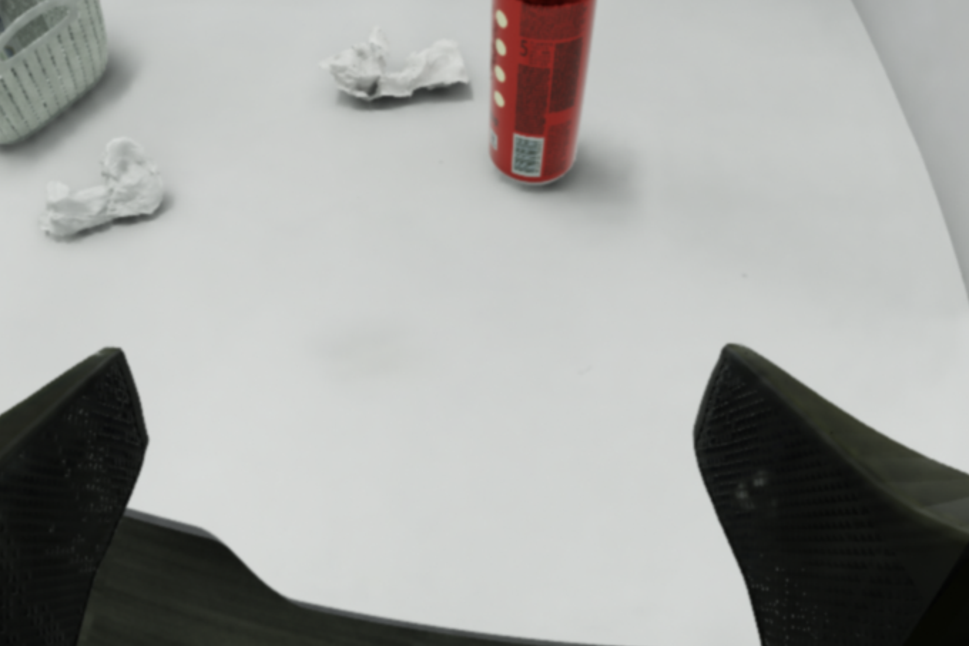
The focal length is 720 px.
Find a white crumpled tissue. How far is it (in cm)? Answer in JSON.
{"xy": [435, 67], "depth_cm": 49.0}
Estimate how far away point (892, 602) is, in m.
0.060
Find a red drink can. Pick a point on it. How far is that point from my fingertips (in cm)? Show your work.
Where the fingertips would meet: at (419, 395), depth ≈ 12.1 cm
Red drink can: at (556, 44), depth ≈ 35.4 cm
Forward = object depth - fingertip depth = 35.4 - 12.1 = 23.3 cm
Right of the fingertips ≈ 6.6 cm
Down from the fingertips ≈ -13.4 cm
Straight-line distance = √(forward² + right² + down²) = √(23.3² + 6.6² + (-13.4)²) = 27.7 cm
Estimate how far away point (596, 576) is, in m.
0.303
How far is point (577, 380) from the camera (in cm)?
36.6
